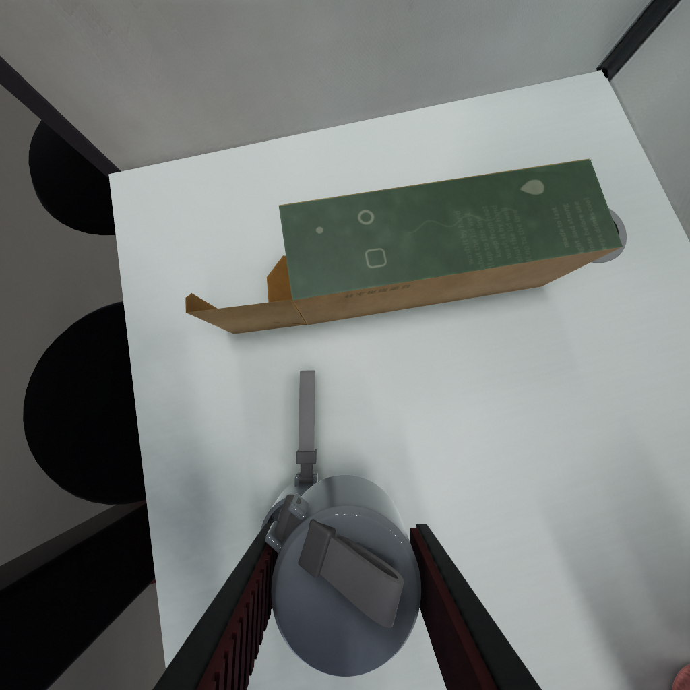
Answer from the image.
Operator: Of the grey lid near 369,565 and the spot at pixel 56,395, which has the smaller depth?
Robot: grey lid near 369,565
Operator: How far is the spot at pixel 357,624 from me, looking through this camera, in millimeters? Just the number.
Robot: 82
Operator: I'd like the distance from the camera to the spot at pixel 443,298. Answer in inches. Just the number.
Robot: 7.9
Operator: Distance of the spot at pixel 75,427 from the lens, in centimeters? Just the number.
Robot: 49.0
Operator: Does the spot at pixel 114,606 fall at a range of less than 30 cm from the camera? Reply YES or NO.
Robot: NO
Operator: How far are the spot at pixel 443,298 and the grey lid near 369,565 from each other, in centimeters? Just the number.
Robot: 17.8
